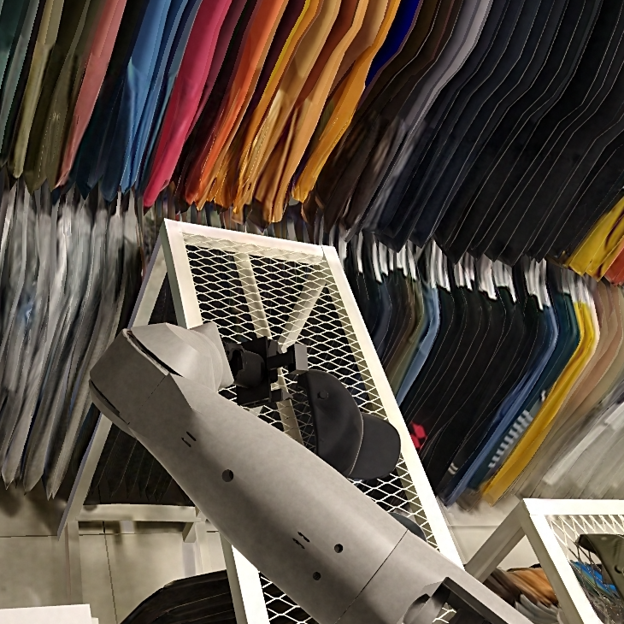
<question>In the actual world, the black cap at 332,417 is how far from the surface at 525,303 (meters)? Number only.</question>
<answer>1.20</answer>
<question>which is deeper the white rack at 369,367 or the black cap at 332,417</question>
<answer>white rack</answer>
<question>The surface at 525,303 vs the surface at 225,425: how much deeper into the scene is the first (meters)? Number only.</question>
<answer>1.69</answer>
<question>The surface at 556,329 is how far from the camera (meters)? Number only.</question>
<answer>2.51</answer>
